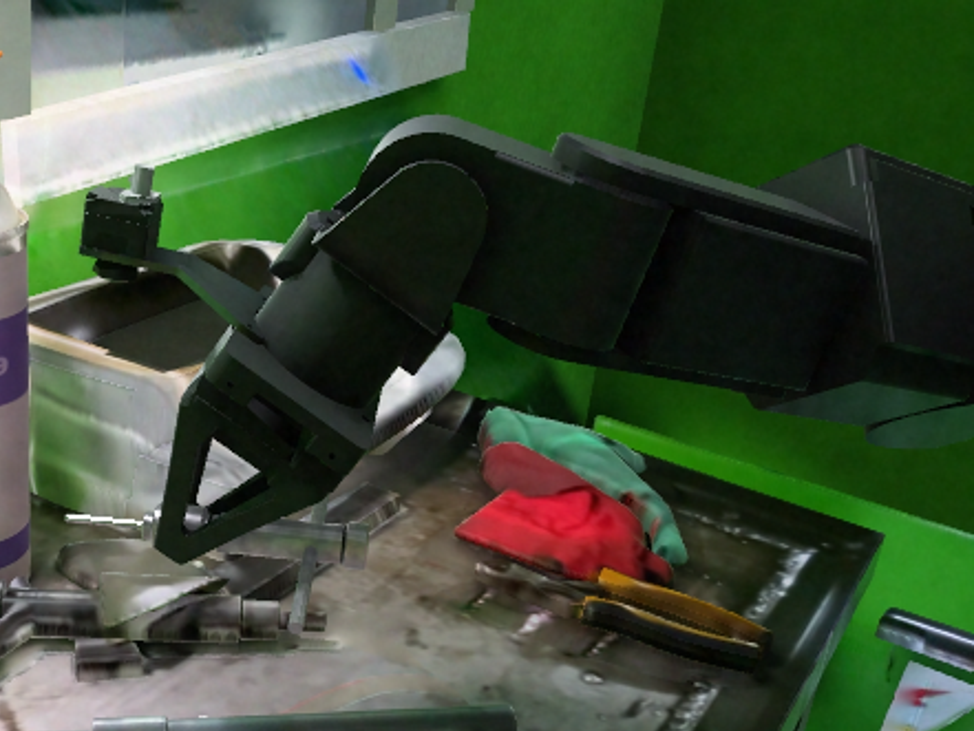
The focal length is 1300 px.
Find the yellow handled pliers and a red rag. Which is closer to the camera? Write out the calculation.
Yellow handled pliers: pixel (705, 634), depth ≈ 69.6 cm
Red rag: pixel (566, 524), depth ≈ 79.6 cm
Depths: 69.6 < 79.6
Closer to the camera: yellow handled pliers
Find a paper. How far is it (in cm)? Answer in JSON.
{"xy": [915, 707], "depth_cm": 97.1}
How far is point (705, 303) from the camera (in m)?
0.504
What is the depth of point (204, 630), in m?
0.648
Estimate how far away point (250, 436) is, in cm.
49.3
